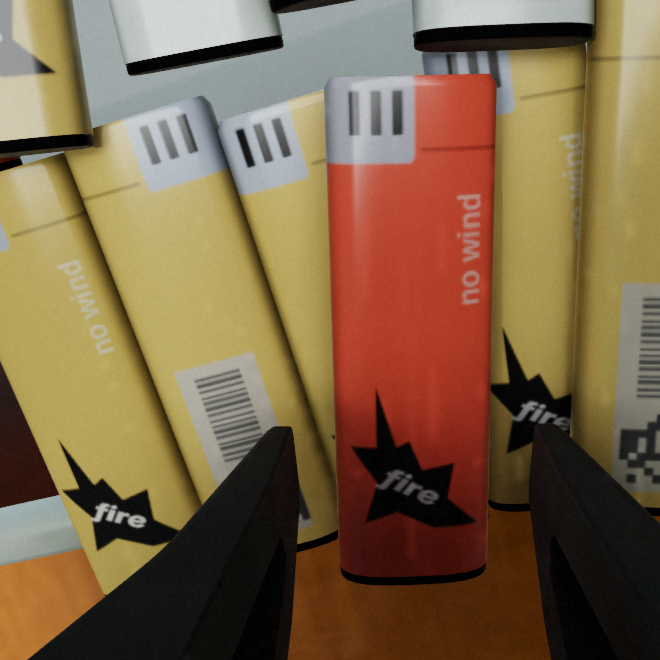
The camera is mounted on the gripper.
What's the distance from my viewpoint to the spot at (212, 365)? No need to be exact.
Somewhere near 0.13 metres.

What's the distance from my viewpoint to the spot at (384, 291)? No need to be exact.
Somewhere near 0.11 metres.

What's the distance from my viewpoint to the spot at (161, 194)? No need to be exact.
Somewhere near 0.12 metres.

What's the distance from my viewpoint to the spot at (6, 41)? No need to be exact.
Somewhere near 0.11 metres.

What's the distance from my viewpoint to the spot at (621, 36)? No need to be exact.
Somewhere near 0.10 metres.

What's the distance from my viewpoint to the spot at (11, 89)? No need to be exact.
Somewhere near 0.11 metres.

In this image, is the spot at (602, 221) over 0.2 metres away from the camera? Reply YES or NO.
NO.

